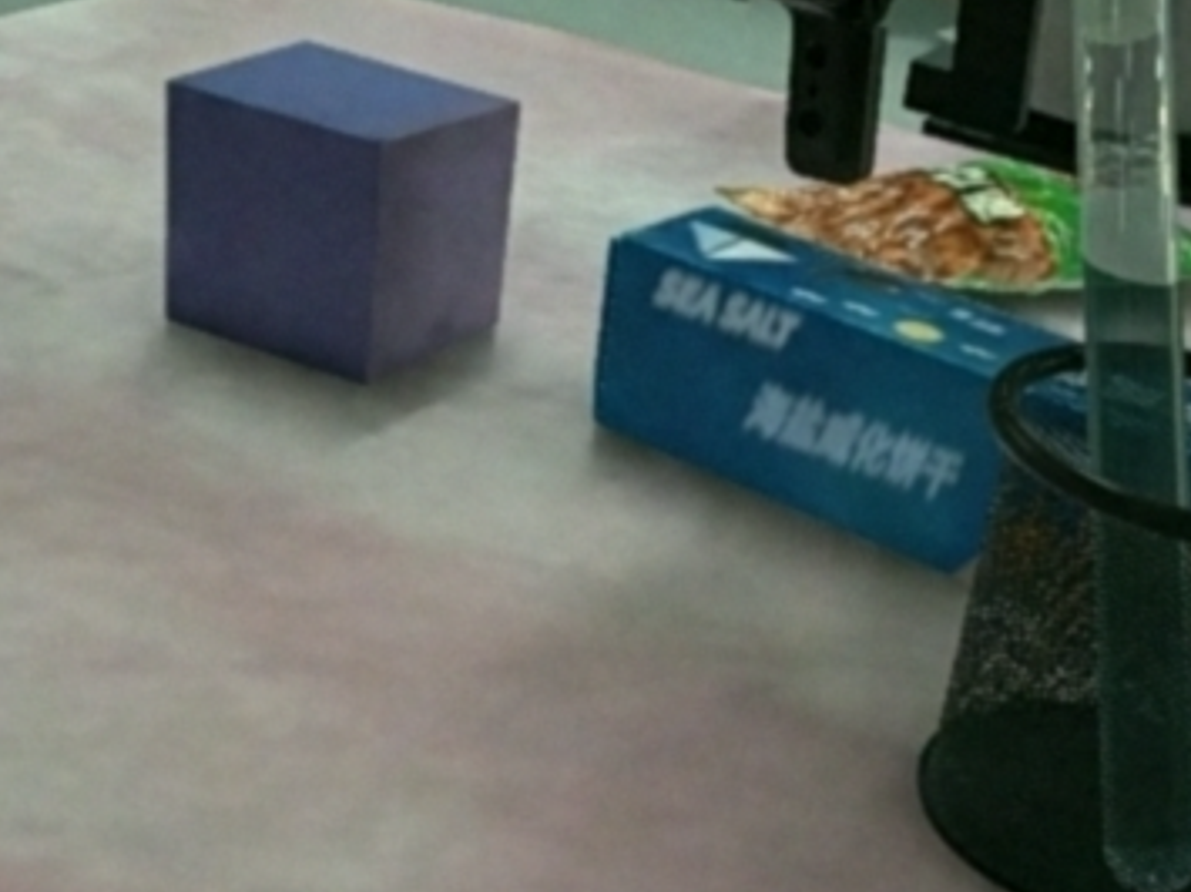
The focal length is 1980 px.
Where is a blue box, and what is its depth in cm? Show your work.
Location: (857, 370)
Edge pixels: (756, 492), (856, 258)
Apparent size = sqrt((856 - 756)**2 + (492 - 258)**2) = 254 px
Actual size ~ 7.2 cm
Depth = focal length * actual size / apparent size = 1980 * 7.2 / 254 = 56.1 cm
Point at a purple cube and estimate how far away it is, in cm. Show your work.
Location: (360, 239)
Edge pixels: (164, 195), (506, 230)
Apparent size = sqrt((506 - 164)**2 + (230 - 195)**2) = 344 px
Actual size ~ 9.9 cm
Depth = focal length * actual size / apparent size = 1980 * 9.9 / 344 = 57.0 cm
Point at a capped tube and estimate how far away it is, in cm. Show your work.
Location: (1118, 367)
Edge pixels: (1080, 229), (1180, 225)
Apparent size = sqrt((1180 - 1080)**2 + (229 - 225)**2) = 100 px
Actual size ~ 2.0 cm
Depth = focal length * actual size / apparent size = 1980 * 2.0 / 100 = 39.6 cm
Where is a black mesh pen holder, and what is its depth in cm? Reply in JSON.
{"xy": [1058, 850], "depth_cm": 42.0}
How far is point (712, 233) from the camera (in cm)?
55.9
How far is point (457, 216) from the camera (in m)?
0.579
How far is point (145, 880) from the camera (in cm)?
36.8
